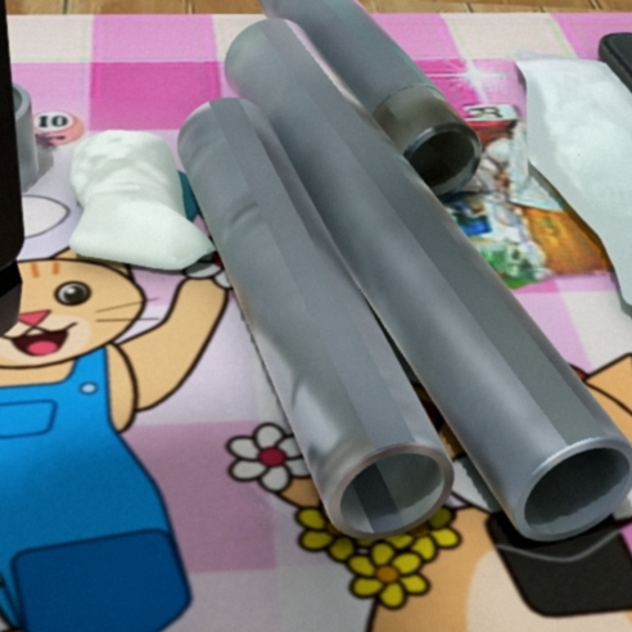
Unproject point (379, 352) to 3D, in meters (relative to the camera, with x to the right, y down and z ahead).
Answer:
(0.013, 0.008, 0.262)

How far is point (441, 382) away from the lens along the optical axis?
0.877 ft

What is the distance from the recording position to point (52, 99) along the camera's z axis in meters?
0.387

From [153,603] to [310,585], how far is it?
3.0 cm

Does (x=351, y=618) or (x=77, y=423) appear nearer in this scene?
(x=351, y=618)

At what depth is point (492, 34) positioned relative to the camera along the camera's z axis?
1.426 ft

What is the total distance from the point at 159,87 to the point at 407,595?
206mm

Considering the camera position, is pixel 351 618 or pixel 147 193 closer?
pixel 351 618

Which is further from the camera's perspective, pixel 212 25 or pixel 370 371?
pixel 212 25

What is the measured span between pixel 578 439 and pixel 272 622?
0.067 m

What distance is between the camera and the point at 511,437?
0.247 meters

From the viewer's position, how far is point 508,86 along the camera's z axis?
1.332ft

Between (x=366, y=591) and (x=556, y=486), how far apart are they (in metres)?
0.048

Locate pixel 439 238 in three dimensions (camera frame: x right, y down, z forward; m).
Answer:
(0.028, -0.018, 0.289)

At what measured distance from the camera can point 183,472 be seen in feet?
0.879

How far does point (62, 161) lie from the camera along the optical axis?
360 mm

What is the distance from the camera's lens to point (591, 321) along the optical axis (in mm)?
314
